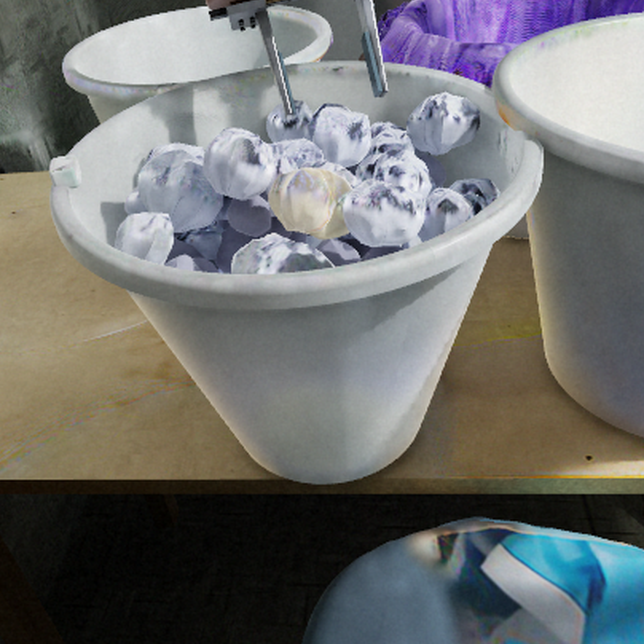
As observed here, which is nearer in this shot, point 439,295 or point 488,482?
point 439,295

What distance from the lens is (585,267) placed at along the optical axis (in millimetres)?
457

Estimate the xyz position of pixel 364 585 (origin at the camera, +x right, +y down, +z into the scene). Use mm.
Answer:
(30, 184, 500)

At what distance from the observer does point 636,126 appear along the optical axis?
596 millimetres

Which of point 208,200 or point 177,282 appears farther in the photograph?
point 208,200

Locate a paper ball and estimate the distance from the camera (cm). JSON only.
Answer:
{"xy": [338, 142], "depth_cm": 46.7}

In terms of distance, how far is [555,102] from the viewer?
22.08 inches

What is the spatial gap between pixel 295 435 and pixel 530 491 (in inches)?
7.61

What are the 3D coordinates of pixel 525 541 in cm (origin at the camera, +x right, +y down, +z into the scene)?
(14.7, 15.8, 51.4)

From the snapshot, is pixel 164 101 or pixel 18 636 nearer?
pixel 164 101

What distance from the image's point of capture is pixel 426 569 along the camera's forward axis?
0.504m

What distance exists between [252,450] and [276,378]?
0.138 meters

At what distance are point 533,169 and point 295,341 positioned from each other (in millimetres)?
164

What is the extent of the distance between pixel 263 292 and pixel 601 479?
33.1 cm

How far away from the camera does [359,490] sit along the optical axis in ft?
1.786

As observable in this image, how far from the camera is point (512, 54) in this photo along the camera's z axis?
1.653ft

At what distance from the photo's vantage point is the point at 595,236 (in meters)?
0.431

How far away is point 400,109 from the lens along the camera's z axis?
0.539 metres
